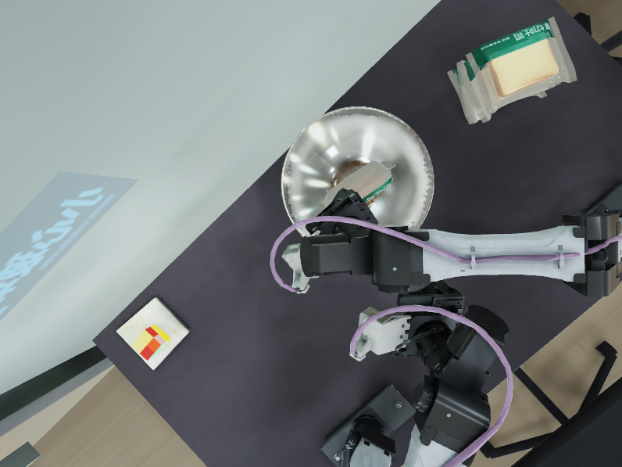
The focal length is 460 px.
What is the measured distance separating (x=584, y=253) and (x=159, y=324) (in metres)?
0.855

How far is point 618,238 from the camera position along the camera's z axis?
566 mm

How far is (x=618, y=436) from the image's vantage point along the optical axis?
1.214 metres

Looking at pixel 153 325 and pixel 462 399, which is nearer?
pixel 462 399

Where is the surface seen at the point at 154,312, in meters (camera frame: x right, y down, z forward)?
(-0.351, 0.177, 1.048)

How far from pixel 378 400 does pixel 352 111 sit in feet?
1.940

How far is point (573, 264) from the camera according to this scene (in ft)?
1.717

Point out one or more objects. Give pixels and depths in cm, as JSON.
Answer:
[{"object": "wrapped bread pack", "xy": [541, 52], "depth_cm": 79.2}]

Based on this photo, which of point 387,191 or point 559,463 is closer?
point 387,191

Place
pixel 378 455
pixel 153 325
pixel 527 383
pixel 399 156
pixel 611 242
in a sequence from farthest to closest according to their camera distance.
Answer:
pixel 527 383, pixel 153 325, pixel 399 156, pixel 378 455, pixel 611 242

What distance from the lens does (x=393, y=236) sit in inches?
22.55

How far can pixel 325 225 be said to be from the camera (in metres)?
0.725

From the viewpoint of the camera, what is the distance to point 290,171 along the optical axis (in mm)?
902

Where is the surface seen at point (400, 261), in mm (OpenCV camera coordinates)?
(111, 35, 573)

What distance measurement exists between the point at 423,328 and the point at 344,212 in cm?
21.2

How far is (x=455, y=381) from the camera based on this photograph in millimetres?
586

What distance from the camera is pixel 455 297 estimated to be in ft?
2.282

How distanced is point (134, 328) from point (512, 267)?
0.838 m
